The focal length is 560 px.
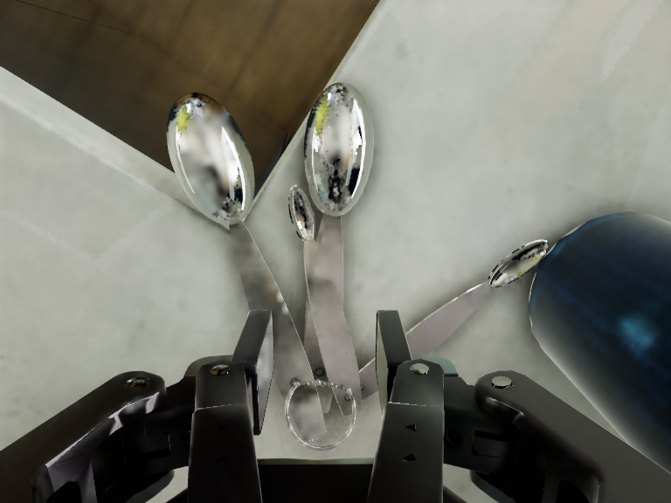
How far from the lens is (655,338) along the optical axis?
156mm

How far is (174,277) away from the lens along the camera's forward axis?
22.7 centimetres

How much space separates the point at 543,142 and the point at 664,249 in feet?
0.202

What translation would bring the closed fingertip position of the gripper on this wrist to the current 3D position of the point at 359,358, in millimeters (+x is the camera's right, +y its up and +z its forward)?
(14, -18, 60)

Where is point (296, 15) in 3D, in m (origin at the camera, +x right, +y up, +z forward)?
(-0.073, 0.442, 1.046)

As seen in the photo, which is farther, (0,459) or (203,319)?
(203,319)

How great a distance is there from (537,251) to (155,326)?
0.160 m

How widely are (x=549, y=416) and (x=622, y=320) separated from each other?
72 millimetres

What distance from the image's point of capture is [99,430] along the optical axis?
11.4 cm

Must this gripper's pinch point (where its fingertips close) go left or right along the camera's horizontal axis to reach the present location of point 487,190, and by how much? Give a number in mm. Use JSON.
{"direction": "right", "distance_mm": 65}

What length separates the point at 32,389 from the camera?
0.237 meters

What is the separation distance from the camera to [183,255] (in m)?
0.224

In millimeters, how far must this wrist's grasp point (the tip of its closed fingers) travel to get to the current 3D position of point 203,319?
72

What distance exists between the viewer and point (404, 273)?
0.759ft

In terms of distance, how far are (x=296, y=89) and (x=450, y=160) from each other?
916mm

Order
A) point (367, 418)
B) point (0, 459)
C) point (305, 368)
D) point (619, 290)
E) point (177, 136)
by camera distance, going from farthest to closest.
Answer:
1. point (367, 418)
2. point (305, 368)
3. point (177, 136)
4. point (619, 290)
5. point (0, 459)

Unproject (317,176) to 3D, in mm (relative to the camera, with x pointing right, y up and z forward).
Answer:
(-7, 27, 206)

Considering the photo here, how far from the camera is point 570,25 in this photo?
207mm

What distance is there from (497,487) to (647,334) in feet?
0.223

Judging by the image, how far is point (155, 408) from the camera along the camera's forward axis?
12.6 cm

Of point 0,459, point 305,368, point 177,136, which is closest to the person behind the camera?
point 0,459

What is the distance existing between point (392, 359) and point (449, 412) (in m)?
0.022

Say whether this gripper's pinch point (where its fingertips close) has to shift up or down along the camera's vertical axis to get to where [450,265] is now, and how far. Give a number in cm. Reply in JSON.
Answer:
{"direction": "up", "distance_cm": 2.2}

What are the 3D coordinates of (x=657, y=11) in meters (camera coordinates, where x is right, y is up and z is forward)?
(0.119, 0.089, 0.208)

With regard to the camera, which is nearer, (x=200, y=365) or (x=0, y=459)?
(x=0, y=459)

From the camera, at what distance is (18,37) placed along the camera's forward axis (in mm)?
391

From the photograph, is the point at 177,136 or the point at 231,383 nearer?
the point at 231,383
